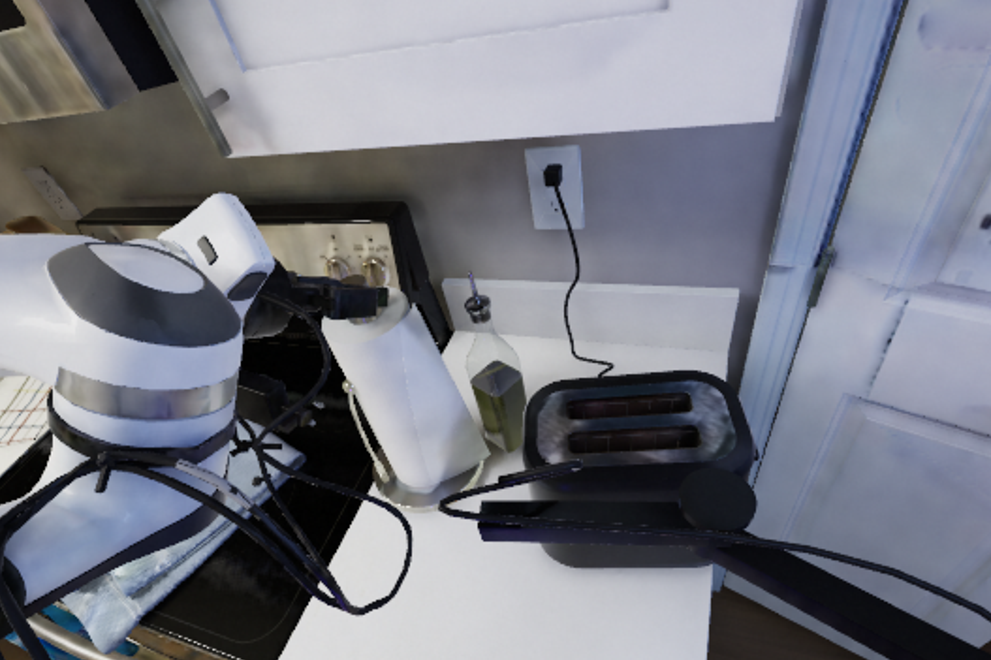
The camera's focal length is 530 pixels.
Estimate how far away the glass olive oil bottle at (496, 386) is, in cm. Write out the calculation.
True size ≈ 6.9 cm
Edges: (474, 392), (522, 380)
Size in the image = sqrt((522 - 474)^2 + (392 - 380)^2) = 49 px
Distance from the camera = focal length * true size / size in the image = 530 * 6.9 / 49 = 74.6 cm
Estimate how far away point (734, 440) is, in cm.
52.1
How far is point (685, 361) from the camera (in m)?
0.855
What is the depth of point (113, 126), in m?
0.971
